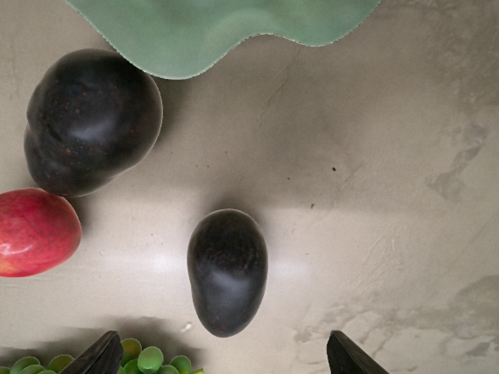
**Fingertips to the black avocado at (216, 300), what's the distance?
[1] 2.4 cm
[2] 4.4 cm
[3] 1.3 cm
[4] 8.1 cm**
2

**The red apple at (23, 220): still ahead of the fingertips after they advance 12 cm in the direction they face?
[1] No
[2] Yes**
1

**Could you tell me how far to the left or right the red apple at (23, 220) is from the fingers?
[1] right by 11.5 cm
[2] left by 11.5 cm**
2

